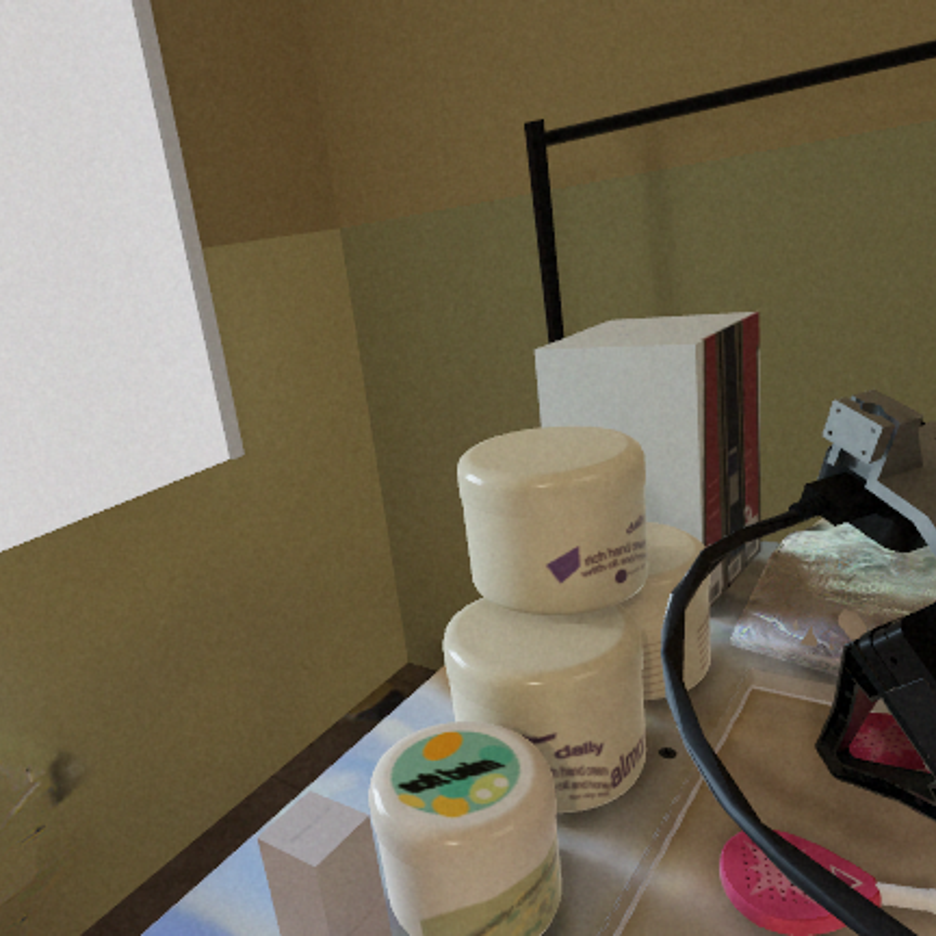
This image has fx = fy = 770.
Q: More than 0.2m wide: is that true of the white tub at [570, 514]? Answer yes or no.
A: no
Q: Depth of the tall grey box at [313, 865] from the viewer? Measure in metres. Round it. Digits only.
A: 0.23
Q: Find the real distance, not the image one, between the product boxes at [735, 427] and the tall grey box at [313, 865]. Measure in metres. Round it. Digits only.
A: 0.39
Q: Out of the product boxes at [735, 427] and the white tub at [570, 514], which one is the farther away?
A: product boxes
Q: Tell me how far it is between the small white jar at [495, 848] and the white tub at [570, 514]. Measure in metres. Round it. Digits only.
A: 0.14
